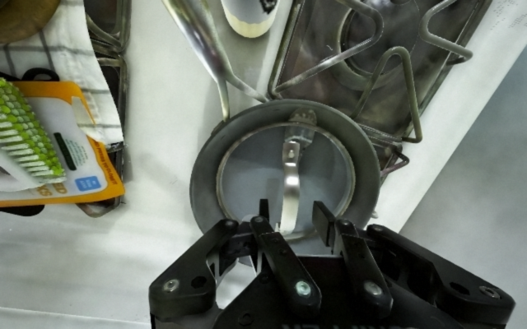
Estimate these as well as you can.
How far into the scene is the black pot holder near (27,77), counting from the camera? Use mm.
174 millimetres.
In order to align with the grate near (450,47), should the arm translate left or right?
Right.
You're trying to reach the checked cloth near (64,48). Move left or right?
Left.
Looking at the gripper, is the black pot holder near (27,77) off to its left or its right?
Left.
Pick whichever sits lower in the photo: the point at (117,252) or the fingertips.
The point at (117,252).
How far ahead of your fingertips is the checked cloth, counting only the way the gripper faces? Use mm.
36 millimetres.
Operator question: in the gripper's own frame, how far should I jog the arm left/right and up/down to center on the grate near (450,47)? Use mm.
Right: 181 millimetres / up: 160 millimetres.
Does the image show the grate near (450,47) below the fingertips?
No.
